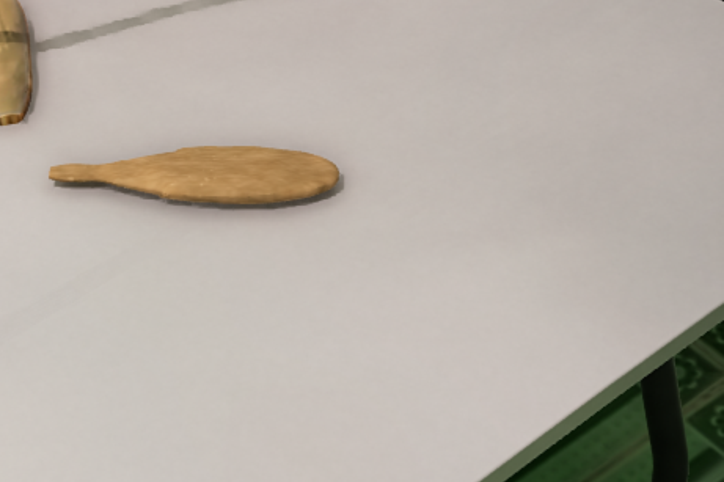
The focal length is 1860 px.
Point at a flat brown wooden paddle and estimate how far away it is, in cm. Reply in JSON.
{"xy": [215, 164], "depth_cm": 69.5}
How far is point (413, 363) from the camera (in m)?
0.63
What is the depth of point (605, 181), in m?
0.69
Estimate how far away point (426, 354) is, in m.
0.63
